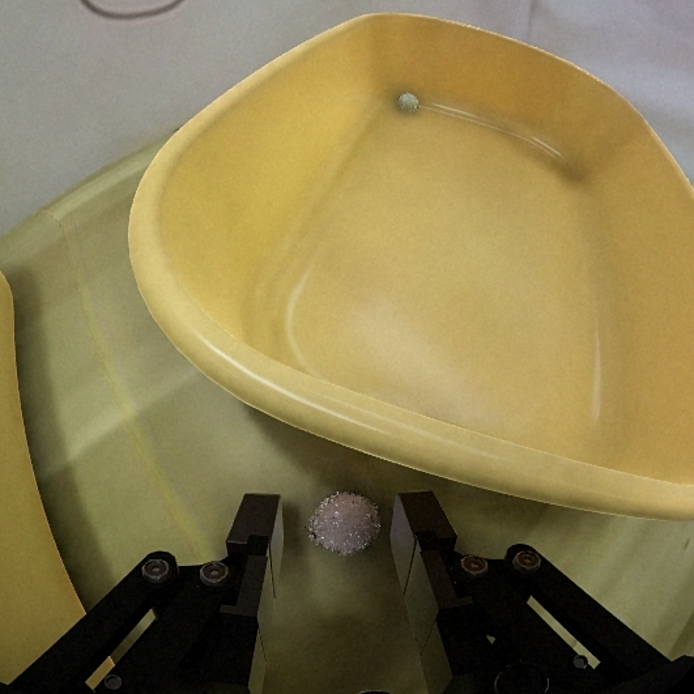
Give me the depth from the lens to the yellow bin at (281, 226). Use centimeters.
Approx. 11.8 cm.
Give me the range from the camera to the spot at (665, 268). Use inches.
Approx. 3.6 in.
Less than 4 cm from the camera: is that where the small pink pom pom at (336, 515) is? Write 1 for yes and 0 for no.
0
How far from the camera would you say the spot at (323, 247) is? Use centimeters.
Approx. 13.0 cm.
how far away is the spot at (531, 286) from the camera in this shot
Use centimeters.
Approx. 12.9 cm.
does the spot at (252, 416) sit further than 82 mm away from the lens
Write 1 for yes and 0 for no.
1
